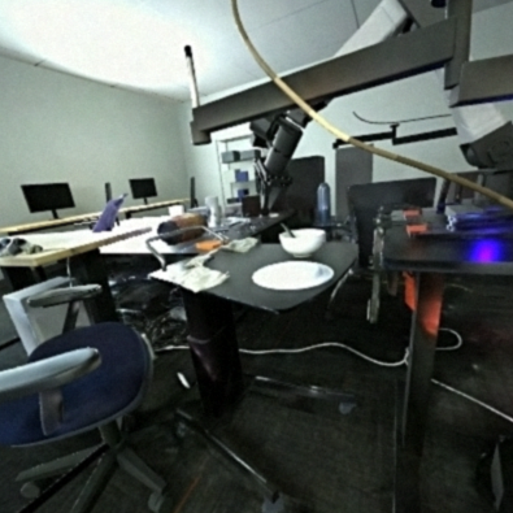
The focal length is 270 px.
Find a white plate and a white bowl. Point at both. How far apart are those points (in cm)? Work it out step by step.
White plate: pixel (308, 274), depth: about 60.6 cm
White bowl: pixel (303, 243), depth: about 73.7 cm
Gap across the image: about 8.7 cm
Depth gap = 73.7 - 60.6 = 13.1 cm
Distance = sqrt(gap across the image^2 + depth gap^2) = sqrt(8.7^2 + 13.1^2) = 15.7 cm
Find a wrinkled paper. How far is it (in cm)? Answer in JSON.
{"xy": [201, 278], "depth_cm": 69.2}
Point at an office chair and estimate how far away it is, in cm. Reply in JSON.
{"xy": [73, 375], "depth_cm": 50.5}
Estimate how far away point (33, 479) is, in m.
0.894
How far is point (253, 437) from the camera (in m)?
1.037
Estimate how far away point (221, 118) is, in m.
0.276
